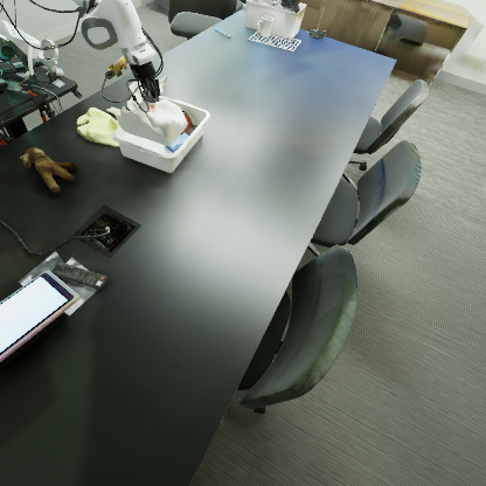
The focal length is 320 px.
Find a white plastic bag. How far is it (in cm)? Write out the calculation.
Position in the image: (138, 123)
Endpoints: (121, 107), (184, 128)
Size in the image = √((184 - 121)² + (128 - 107)²) = 66 px
Actual size ≈ 22.9 cm
Depth = focal length · actual size / size in the image = 320 · 22.9 / 66 = 111.0 cm
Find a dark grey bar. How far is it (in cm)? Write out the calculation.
Position in the image: (99, 282)
Endpoints: (53, 267), (105, 283)
Size in the image = √((105 - 53)² + (283 - 267)²) = 54 px
Actual size ≈ 16.4 cm
Depth = focal length · actual size / size in the image = 320 · 16.4 / 54 = 97.2 cm
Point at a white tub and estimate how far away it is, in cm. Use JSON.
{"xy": [287, 20], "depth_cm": 206.1}
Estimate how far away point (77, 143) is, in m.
1.304
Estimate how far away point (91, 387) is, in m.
0.775
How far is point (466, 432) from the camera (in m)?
1.482
